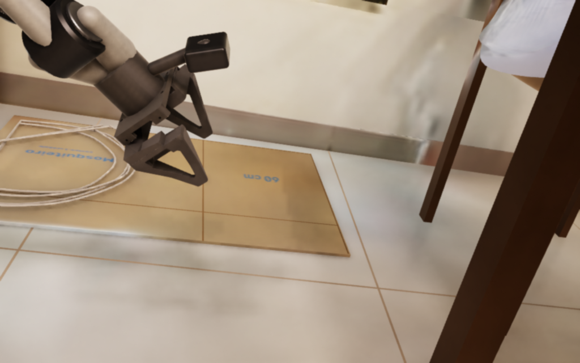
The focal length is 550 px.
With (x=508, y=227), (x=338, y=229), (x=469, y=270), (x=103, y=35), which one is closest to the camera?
(x=103, y=35)

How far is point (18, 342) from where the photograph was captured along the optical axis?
799 mm

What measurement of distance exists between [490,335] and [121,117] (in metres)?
0.596

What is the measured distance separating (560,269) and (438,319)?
0.455 metres

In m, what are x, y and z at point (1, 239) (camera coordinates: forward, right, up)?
(1.004, -0.528, -0.105)

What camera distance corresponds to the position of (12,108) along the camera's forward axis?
1.526m

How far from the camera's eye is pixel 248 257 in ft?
3.616

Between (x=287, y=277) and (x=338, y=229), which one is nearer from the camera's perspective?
(x=287, y=277)

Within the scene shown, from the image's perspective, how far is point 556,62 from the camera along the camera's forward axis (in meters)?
0.668

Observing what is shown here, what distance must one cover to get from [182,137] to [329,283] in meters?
0.617

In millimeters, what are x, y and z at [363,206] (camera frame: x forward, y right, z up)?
(1405, 188, -63)

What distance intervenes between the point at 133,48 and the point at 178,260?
22.87 inches

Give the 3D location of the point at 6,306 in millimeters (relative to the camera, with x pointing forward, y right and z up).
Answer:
(857, -443, -195)

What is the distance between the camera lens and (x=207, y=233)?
1.140 metres

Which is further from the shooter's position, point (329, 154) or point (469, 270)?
point (329, 154)

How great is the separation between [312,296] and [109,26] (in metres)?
0.666

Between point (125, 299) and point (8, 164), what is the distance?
531 mm

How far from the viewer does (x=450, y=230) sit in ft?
4.519

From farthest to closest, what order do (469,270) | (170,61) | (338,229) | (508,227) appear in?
(338,229) → (469,270) → (508,227) → (170,61)

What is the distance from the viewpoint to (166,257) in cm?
104.9

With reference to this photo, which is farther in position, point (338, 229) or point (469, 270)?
point (338, 229)

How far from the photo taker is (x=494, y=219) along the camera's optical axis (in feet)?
2.490

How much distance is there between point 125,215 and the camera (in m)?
1.141
